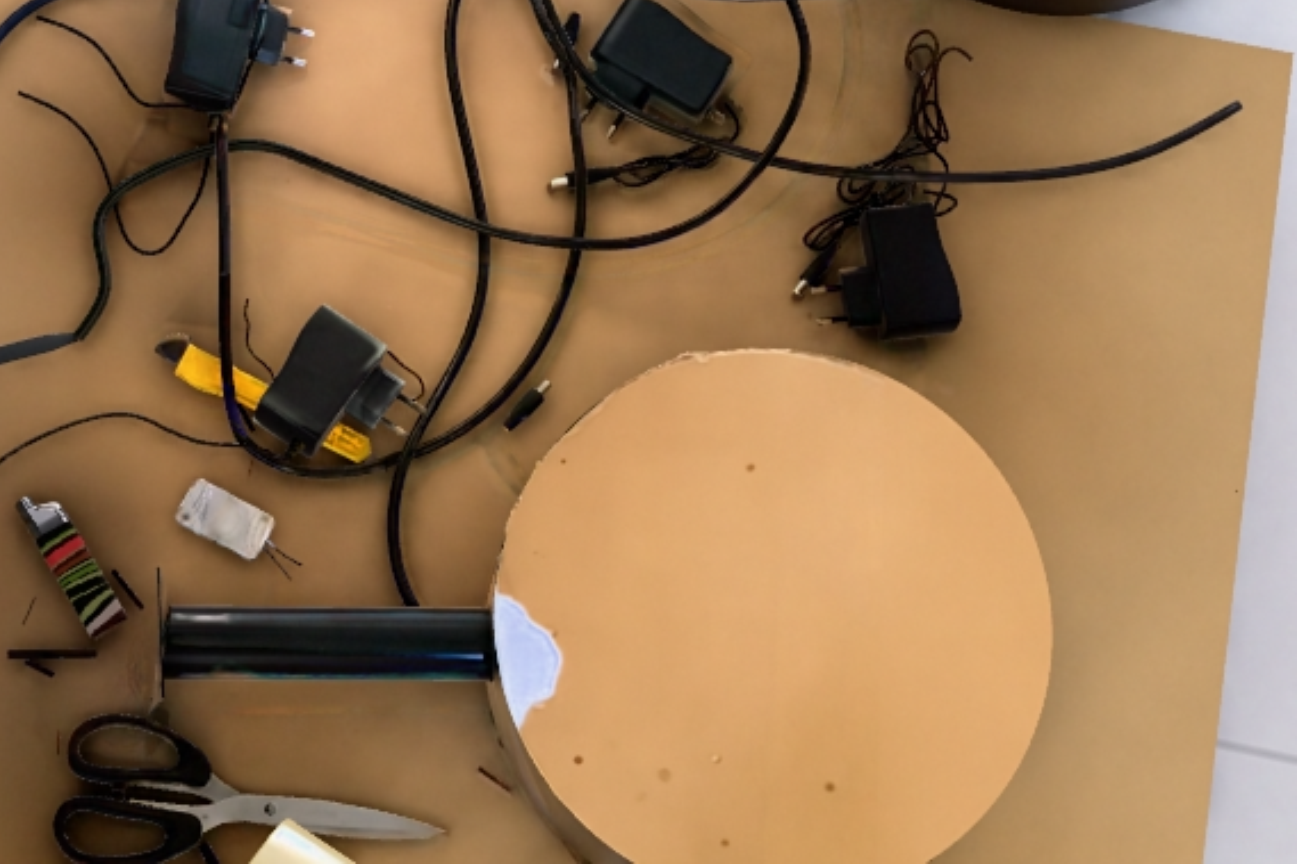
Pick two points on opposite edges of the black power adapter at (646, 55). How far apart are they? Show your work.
Physical size ~ 7.6 cm
Edge pixels: (604, 27), (713, 100)
Size in the image = sqrt((713 - 604)**2 + (100 - 27)**2) = 131 px
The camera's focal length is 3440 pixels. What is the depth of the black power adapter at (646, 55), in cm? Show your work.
Depth = focal length * physical size / size in the image = 3440 * 7.6 / 131 = 199.6 cm
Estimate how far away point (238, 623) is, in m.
1.849
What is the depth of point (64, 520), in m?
1.905
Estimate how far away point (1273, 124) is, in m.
2.059
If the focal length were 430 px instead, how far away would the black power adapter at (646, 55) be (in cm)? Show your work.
Depth = focal length * physical size / size in the image = 430 * 7.6 / 131 = 24.9 cm
